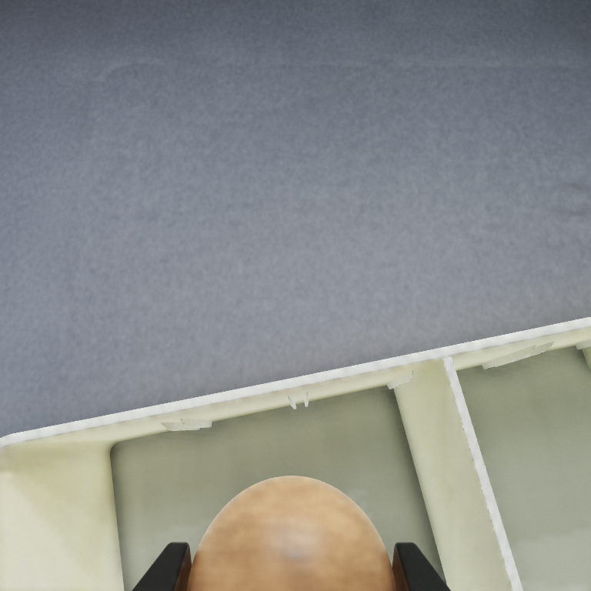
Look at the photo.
### How much more forward travel do the fingers need to be level with the divider @ (432, 401) in cm?
The divider @ (432, 401): 3.1 cm.

### Should the TCP slide left or right to align with the divider @ (432, 401)?
My answer: right.

